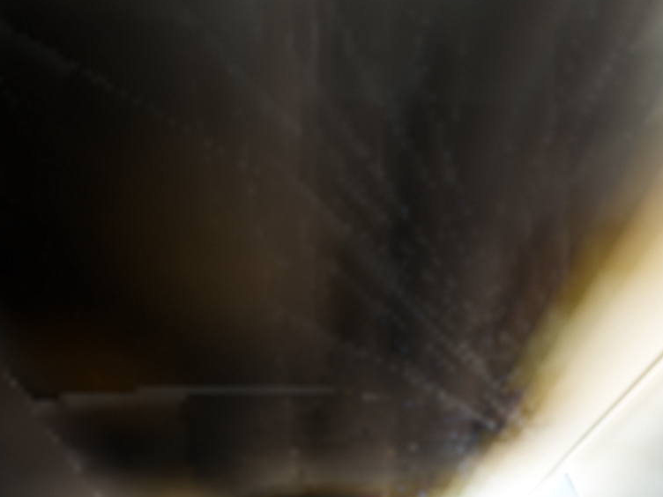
Relative to point 411,29, point 443,317 is further back by 10 centimeters.
Point 377,310 appears at a camera distance of 23 centimeters.
Point 20,292 and point 149,138 differ in depth, and the closer of them is point 149,138.
Point 597,173 lies at roughly 17 centimeters from the camera.
The direct distance between point 443,317 and point 149,138 works out to 21 centimeters.
The distance separating point 20,292 and point 377,310 is roughly 23 centimeters.
Measured point to point, point 411,29 and point 597,173 are 13 centimeters apart.
The camera's distance to point 70,153 comes out to 17 centimeters.
